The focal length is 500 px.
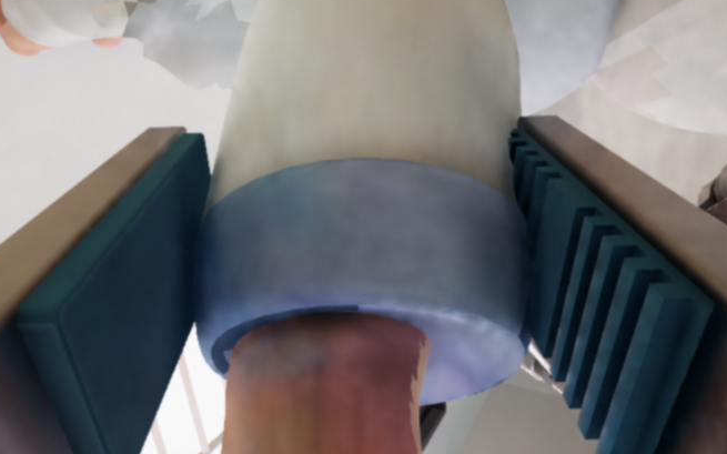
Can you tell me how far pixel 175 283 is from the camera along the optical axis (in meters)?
0.062

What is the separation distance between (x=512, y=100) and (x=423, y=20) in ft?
0.061

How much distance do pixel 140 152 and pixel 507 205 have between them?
4.8 cm

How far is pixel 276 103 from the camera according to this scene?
2.73 inches

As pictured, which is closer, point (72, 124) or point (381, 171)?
point (381, 171)

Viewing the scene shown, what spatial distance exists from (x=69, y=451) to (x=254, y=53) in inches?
2.50

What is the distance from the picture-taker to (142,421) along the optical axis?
1.97 inches

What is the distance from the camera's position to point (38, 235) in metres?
0.045

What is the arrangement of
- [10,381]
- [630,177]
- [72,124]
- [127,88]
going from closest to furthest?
[10,381] → [630,177] → [72,124] → [127,88]

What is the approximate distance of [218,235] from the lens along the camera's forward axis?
6.3 cm

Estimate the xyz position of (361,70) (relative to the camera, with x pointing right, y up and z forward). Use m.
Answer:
(0.000, 0.021, 0.068)

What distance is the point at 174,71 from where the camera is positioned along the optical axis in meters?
0.141

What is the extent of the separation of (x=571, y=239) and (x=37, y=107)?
31.46 inches

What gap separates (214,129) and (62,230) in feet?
3.188

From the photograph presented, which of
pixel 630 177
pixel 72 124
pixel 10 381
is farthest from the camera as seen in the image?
pixel 72 124

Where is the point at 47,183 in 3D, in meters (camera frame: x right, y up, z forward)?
(-0.450, 0.061, 0.696)

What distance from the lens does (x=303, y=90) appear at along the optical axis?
0.224 ft

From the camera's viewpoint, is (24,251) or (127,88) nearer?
(24,251)

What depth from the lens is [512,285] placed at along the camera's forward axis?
0.202 feet

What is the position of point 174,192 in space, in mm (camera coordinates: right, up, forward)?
(-24, 4, 62)

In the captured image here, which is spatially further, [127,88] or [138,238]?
[127,88]

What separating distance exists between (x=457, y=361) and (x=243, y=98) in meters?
0.052

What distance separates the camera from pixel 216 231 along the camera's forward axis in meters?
0.063
